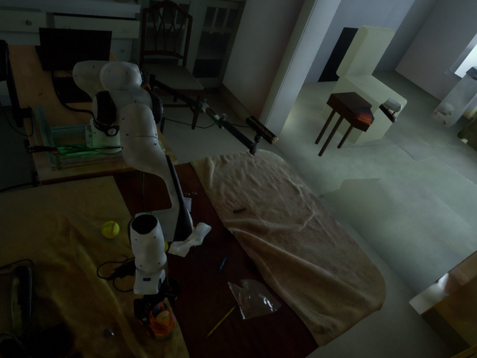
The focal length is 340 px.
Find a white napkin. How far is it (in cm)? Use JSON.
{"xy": [183, 246], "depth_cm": 127.5}
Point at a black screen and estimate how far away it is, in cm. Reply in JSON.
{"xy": [61, 45], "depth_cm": 180.2}
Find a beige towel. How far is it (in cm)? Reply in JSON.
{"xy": [300, 250], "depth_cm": 145.2}
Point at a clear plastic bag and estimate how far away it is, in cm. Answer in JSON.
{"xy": [250, 303], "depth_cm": 118.5}
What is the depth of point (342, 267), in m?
1.45
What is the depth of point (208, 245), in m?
1.37
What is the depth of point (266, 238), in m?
1.46
